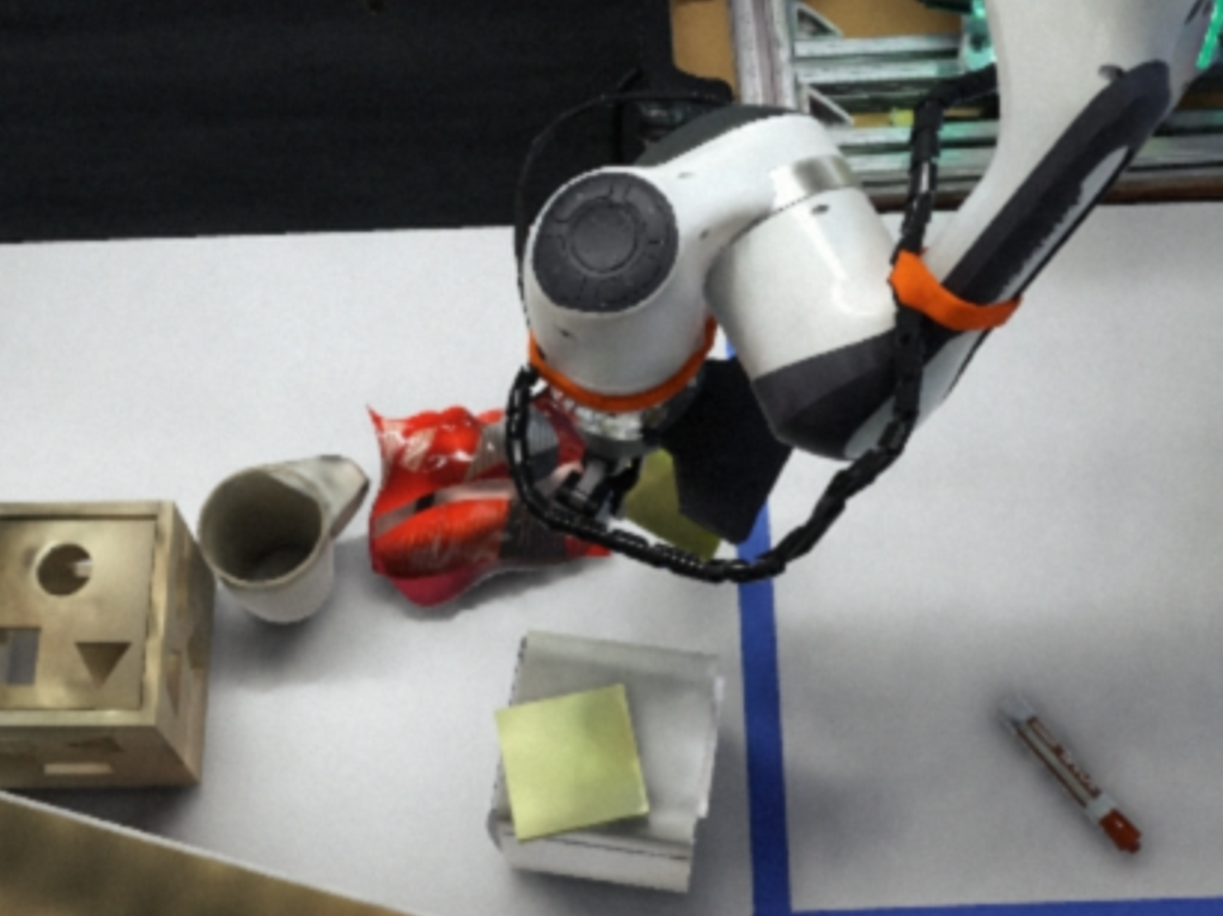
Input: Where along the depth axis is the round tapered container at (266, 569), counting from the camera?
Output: 1.39 meters or so.
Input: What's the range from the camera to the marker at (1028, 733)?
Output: 1.32 meters or so.
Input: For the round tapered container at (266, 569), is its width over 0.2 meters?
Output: No.
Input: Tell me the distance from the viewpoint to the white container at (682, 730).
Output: Approximately 1.20 meters.
